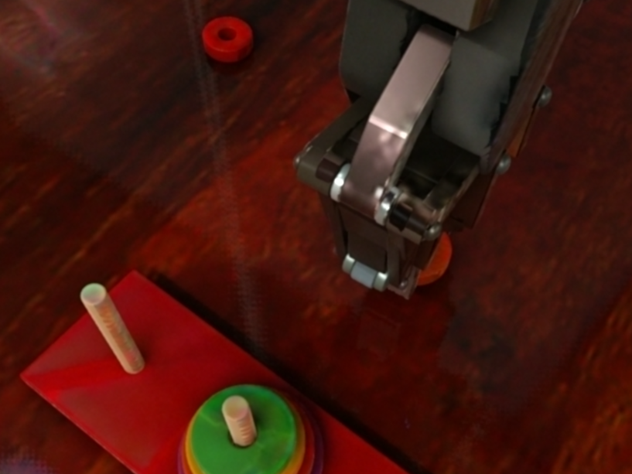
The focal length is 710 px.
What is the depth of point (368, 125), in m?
0.175
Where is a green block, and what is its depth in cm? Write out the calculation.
Location: (269, 426)
Opposite edges: (191, 438), (296, 438)
Apparent size = 296 - 191 = 105 px
Physical size: about 3.4 cm
Distance from the camera = focal length * physical size / apparent size = 710 * 3.4 / 105 = 23.0 cm
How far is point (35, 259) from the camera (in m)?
0.303
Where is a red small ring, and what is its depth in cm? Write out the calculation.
Location: (213, 37)
Opposite edges: (204, 43), (252, 35)
Apparent size = sqrt((252 - 204)^2 + (43 - 35)^2) = 49 px
Physical size: about 2.5 cm
Distance from the camera = focal length * physical size / apparent size = 710 * 2.5 / 49 = 36.2 cm
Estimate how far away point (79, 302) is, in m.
0.295
